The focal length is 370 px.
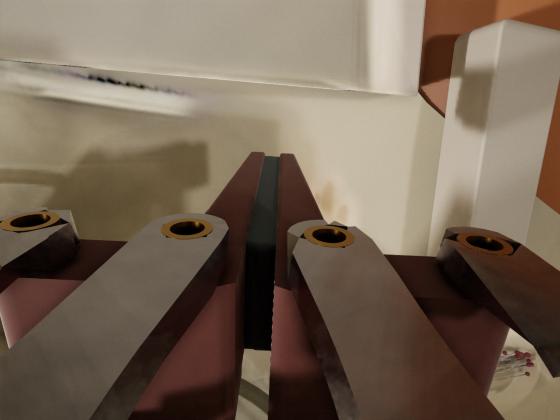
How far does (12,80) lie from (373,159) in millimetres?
177

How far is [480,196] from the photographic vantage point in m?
0.161

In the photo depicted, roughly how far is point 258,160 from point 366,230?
118 mm

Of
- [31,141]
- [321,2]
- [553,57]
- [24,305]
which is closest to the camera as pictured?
[24,305]

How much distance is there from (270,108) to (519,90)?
4.27 inches

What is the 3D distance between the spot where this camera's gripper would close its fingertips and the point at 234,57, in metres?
0.045

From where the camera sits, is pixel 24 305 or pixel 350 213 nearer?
pixel 24 305

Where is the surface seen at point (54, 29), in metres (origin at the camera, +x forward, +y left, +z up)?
(0.098, 0.060, 0.048)

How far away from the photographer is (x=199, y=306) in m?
0.035

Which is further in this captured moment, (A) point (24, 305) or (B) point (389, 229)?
(B) point (389, 229)

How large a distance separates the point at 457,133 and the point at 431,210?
0.045 m

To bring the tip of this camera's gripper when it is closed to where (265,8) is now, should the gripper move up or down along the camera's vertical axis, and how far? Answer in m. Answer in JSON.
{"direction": "up", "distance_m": 0.059}

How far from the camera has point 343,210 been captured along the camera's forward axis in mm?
197

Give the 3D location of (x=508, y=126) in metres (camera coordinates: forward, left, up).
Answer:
(0.157, -0.097, 0.036)

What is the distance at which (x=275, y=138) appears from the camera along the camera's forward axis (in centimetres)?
18.4

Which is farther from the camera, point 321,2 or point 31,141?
point 31,141

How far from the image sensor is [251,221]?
0.061 m

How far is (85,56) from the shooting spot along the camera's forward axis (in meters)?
0.102

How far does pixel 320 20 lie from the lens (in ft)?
0.417

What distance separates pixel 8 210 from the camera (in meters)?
0.188

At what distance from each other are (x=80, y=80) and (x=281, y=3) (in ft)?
0.354

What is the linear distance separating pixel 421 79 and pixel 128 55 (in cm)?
13.8

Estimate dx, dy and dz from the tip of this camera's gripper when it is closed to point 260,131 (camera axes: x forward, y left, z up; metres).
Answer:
(0.073, 0.007, 0.033)

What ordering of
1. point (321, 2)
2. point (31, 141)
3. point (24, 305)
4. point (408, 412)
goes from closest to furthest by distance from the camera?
point (408, 412)
point (24, 305)
point (321, 2)
point (31, 141)

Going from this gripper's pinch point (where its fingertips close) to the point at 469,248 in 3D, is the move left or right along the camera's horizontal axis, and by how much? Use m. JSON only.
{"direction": "right", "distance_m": 0.024}

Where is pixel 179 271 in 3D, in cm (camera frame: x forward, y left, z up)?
(3.4, 0.9, -0.6)

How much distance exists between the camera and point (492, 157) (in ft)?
0.520
